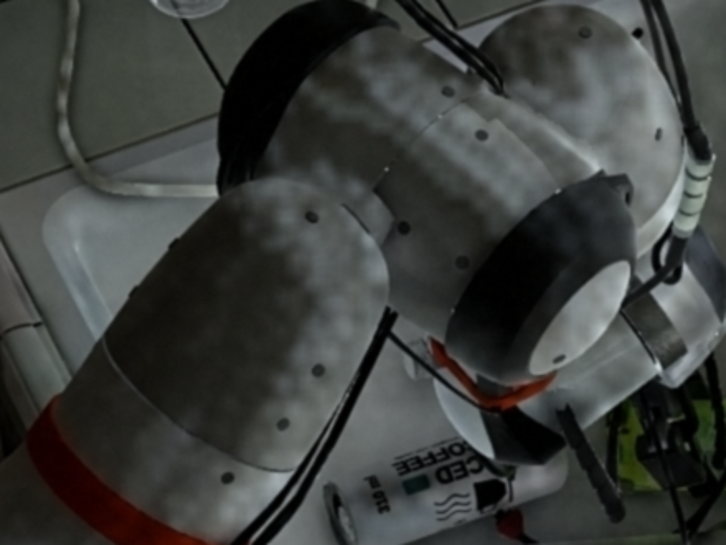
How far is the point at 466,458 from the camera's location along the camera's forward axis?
1992 millimetres

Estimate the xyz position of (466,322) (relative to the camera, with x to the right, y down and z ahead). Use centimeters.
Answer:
(4.7, 2.3, 137.6)

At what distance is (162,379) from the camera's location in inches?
52.68

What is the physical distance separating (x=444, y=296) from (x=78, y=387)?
17.3 centimetres

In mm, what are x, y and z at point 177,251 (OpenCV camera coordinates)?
(-84, -9, 1358)

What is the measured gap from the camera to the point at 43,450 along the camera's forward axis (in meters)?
1.37

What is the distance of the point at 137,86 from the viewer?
1.94m

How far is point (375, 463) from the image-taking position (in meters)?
2.00

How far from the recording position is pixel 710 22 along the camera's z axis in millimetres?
2019

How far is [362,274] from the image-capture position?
52.87 inches

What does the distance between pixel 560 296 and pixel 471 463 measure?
0.64 meters

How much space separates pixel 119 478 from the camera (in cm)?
134.8

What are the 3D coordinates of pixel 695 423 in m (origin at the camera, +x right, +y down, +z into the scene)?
(0.218, 0.099, 1.986)

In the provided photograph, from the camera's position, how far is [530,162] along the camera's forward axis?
4.549ft
